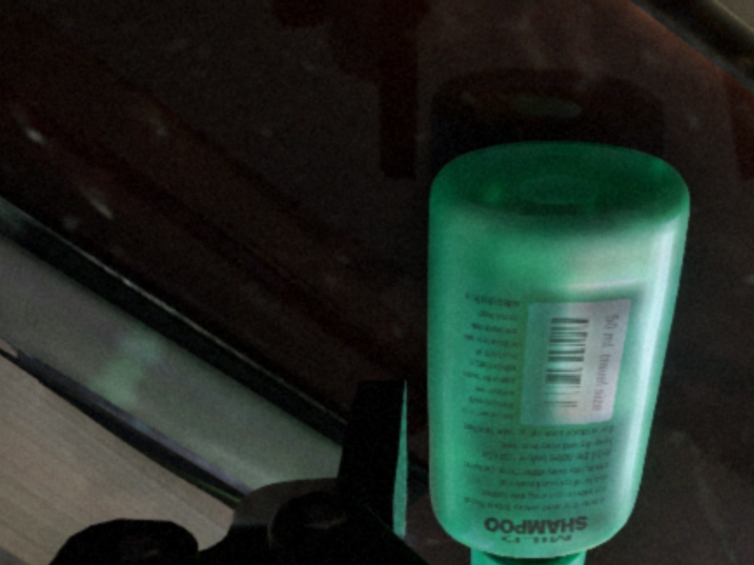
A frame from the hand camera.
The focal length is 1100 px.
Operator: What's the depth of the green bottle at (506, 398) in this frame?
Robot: I'd say 18.2 cm.
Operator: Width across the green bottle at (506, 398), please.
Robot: About 3.9 cm, judging by the image.
